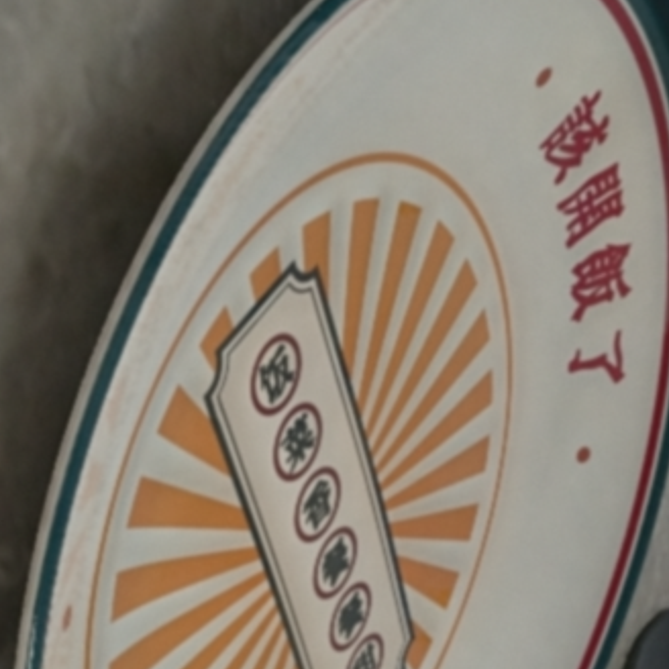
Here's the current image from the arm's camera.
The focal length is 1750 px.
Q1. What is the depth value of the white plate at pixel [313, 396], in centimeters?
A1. 24.8 centimetres, roughly.

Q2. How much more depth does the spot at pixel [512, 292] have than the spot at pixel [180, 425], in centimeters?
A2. 7.1 centimetres more distance.

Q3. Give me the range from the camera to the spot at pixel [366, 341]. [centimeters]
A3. Close to 25.7 centimetres.

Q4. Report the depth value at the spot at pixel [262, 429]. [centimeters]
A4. That's 24.0 centimetres.

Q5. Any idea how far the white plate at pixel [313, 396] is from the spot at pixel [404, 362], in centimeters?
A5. About 2.5 centimetres, straight-line.

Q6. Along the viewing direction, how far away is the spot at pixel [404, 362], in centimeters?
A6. Looks like 26.8 centimetres.

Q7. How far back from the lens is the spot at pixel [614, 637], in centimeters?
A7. Its depth is about 33.3 centimetres.

